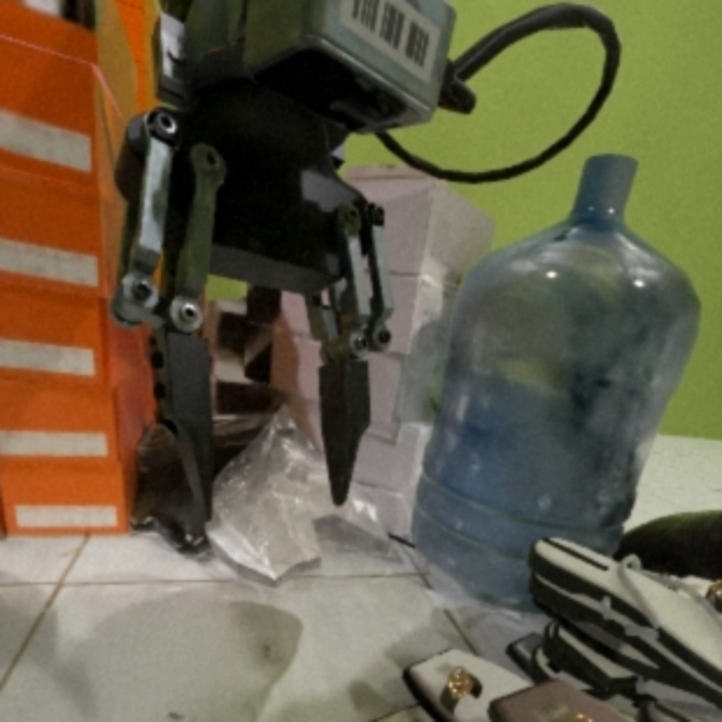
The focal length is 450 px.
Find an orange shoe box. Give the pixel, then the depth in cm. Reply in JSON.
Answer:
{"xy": [64, 133], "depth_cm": 47.9}

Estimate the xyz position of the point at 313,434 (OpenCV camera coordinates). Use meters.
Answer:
(-0.074, 0.140, 0.736)

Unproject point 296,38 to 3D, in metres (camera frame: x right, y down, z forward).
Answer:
(-0.013, -0.066, 0.127)

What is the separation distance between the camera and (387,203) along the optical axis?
2.042 feet

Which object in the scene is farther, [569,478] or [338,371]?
[569,478]

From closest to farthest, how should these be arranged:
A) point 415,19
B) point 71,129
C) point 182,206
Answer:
point 415,19, point 182,206, point 71,129

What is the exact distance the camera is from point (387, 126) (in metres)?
0.166

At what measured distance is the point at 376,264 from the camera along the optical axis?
0.195 metres

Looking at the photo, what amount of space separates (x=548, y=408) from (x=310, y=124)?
34.8 centimetres

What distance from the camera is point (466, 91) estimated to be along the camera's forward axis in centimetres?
16.2

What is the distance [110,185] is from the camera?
0.538 meters

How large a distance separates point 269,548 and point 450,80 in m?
0.441

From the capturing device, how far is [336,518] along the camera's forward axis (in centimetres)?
54.7

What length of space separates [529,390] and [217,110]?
1.192 ft

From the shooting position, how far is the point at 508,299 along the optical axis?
0.465 m

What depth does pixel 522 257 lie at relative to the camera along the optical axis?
479 mm

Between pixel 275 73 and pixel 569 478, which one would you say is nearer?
pixel 275 73

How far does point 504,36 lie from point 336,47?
87 millimetres
